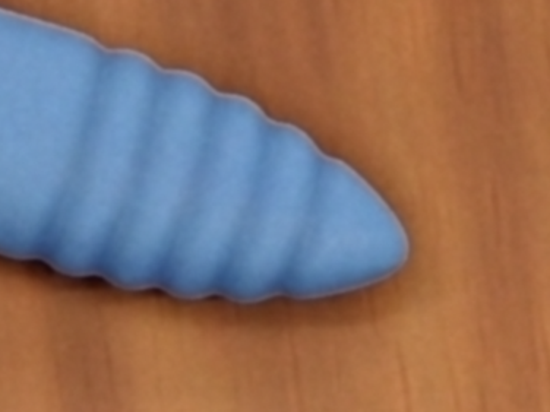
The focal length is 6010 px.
Prompt: So how far away from us is the blue-handled fork at (127, 211) in this picture (inches)?
Response: 23.2

Prompt: the camera and point (473, 301) more than 40 inches apart? Return a boolean.
Response: False

Prompt: How far apart are the blue-handled fork at (127, 211) and point (473, 301) in real space, point to point (inches)?
Response: 1.6

Prompt: What's the as-the-crow-flies distance from point (187, 408) to point (130, 81) (inches)?
Response: 1.3

